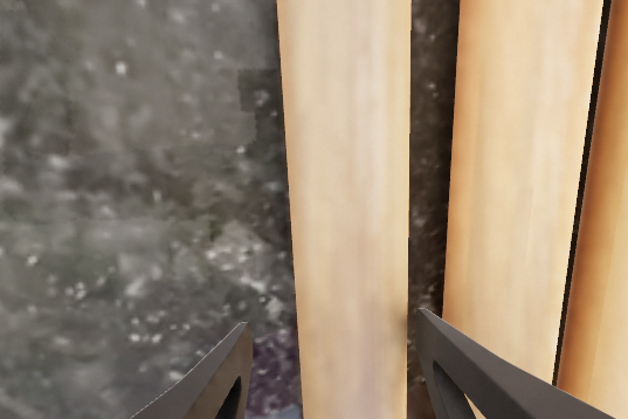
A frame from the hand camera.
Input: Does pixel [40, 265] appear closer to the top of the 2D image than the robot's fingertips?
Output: Yes
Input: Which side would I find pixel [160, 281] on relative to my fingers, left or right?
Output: Left
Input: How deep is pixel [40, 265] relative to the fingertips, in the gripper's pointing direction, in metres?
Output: 0.011 m
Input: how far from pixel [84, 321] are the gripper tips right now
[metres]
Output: 0.093 m
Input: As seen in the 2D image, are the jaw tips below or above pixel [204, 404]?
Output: Above
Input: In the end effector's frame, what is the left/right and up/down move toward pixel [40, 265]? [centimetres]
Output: Left: 10.2 cm / up: 2.0 cm
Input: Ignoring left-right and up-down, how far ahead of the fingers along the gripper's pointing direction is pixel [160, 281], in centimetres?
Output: 1.6 cm
